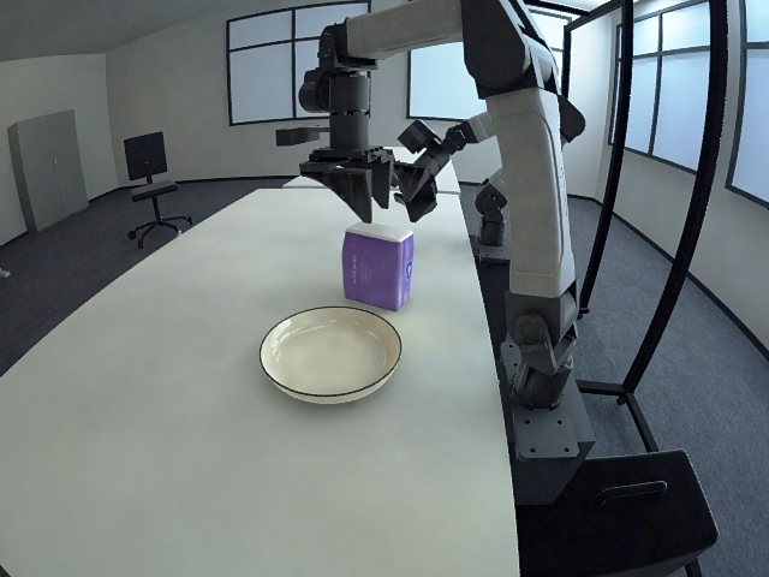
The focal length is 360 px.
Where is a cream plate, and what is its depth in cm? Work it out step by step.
Position in the image: (329, 344)
Edge pixels: (259, 355), (401, 355)
Apparent span = 401 − 259 = 142 px
Actual span ≈ 18.0 cm
Distance from the camera = focal length × actual span / apparent span = 360 × 18.0 / 142 = 45.6 cm
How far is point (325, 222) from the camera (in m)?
0.960
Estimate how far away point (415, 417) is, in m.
0.381
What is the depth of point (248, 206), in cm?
113.3
